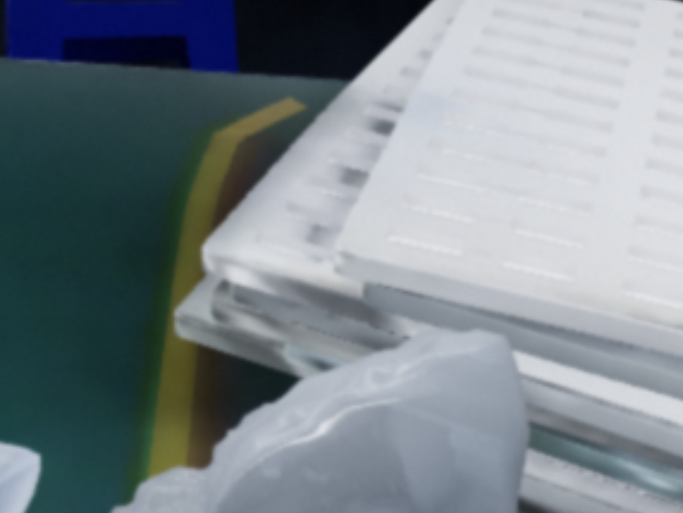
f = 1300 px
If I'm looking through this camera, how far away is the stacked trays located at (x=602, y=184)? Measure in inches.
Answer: I'd say 18.1 inches.
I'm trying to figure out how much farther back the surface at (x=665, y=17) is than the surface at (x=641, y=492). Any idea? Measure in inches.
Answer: Roughly 5.5 inches.
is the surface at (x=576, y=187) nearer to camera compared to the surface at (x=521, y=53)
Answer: Yes
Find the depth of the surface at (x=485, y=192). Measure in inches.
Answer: 17.7 inches, roughly.
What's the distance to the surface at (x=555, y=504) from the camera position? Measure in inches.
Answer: Its depth is about 18.1 inches.
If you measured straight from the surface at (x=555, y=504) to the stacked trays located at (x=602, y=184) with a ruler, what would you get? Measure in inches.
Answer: My estimate is 4.6 inches.
